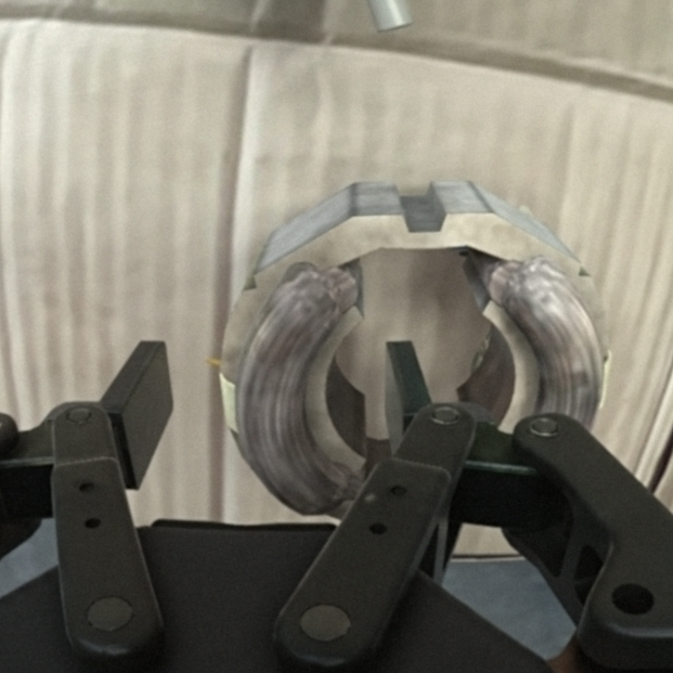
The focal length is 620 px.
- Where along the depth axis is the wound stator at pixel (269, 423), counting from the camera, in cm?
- The estimated depth of the wound stator at pixel (269, 423) from the camera is 13.7 cm.
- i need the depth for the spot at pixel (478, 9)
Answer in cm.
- The range from the camera to the spot at pixel (478, 9) is 15.3 cm.
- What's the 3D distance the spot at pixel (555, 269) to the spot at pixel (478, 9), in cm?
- A straight line from the spot at pixel (555, 269) to the spot at pixel (478, 9) would be 8.0 cm long.
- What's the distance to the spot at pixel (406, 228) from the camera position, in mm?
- The estimated depth of the spot at pixel (406, 228) from the camera is 133 mm.
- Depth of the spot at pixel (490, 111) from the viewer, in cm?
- The spot at pixel (490, 111) has a depth from the camera of 16.5 cm.
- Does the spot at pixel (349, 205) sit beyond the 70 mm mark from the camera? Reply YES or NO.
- YES
